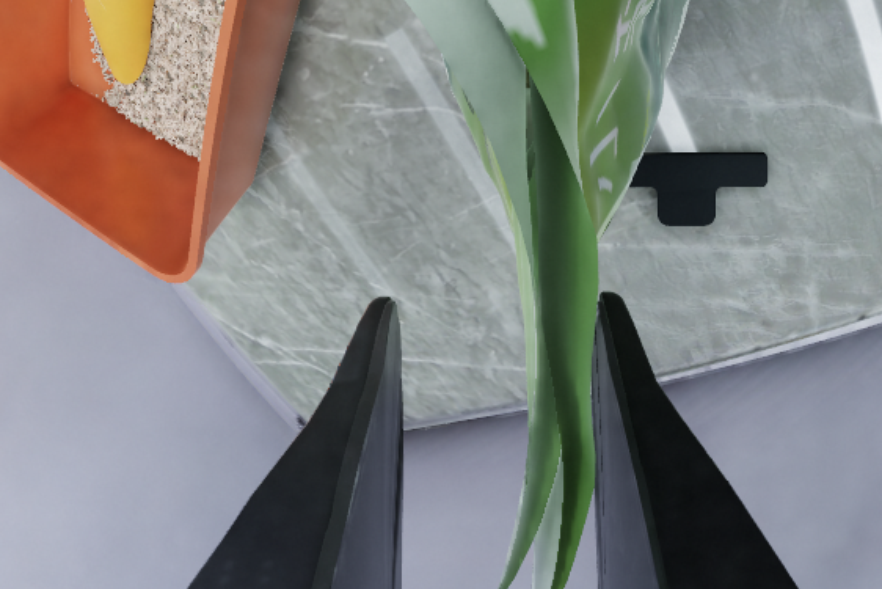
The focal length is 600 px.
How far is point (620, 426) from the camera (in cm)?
9.7
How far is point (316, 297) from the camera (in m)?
0.502
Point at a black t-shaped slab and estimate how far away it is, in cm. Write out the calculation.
Position in the image: (700, 176)
Edge pixels: (698, 152), (698, 226)
Apparent span = 226 - 152 = 74 px
Physical span: about 4.5 cm
Distance = focal length * physical span / apparent span = 600 * 4.5 / 74 = 36.5 cm
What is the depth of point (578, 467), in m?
0.055
